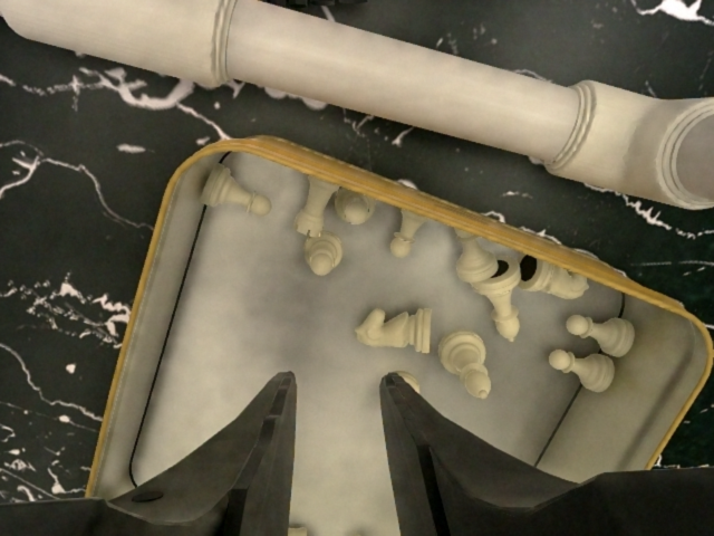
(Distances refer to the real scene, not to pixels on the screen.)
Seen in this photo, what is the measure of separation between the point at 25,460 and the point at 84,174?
0.142 m

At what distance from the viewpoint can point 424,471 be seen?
0.287 ft

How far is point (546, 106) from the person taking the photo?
0.164 meters

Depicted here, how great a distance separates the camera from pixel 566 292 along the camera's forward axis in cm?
20.1

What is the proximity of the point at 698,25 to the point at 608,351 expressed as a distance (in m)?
0.129

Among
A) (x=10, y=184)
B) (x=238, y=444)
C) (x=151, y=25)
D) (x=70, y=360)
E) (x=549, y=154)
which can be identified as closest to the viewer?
(x=238, y=444)

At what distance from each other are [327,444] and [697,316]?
0.177m

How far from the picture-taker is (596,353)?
0.219 metres

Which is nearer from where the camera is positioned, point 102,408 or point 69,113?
point 69,113

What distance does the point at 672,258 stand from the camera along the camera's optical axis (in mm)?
213

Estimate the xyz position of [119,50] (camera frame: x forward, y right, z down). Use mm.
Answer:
(155, -74, -68)

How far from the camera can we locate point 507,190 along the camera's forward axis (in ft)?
0.662

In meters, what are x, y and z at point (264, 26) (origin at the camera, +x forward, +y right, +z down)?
(0.154, -0.029, -0.075)

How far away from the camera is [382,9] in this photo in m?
0.181

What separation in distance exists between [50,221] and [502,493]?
0.664ft

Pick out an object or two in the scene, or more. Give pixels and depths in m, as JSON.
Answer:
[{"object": "white pipe stand", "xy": [620, 133], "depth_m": 0.163}, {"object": "white knight", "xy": [393, 333], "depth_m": 0.201}, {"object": "white pawn", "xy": [316, 251], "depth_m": 0.184}, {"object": "white bishop", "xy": [502, 295], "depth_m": 0.193}]

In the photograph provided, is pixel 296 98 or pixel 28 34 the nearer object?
pixel 28 34

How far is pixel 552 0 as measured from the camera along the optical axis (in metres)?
0.182
